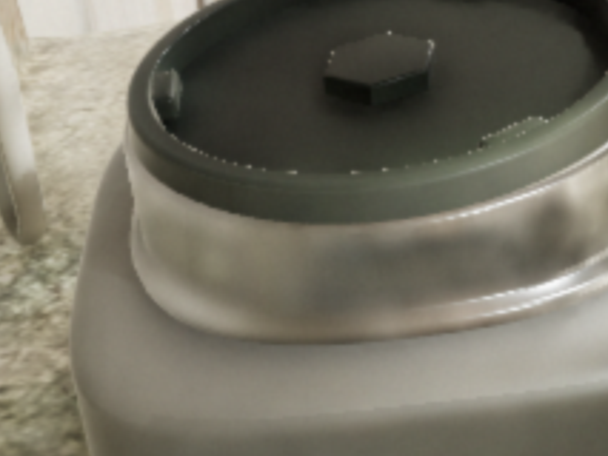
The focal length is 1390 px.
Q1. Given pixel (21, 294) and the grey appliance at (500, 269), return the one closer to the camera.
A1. grey appliance at (500, 269)

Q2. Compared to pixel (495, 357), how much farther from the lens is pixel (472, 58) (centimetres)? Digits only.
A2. 4.7

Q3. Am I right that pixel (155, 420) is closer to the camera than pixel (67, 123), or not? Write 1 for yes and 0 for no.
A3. 1

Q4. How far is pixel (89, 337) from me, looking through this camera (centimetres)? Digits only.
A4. 31.3

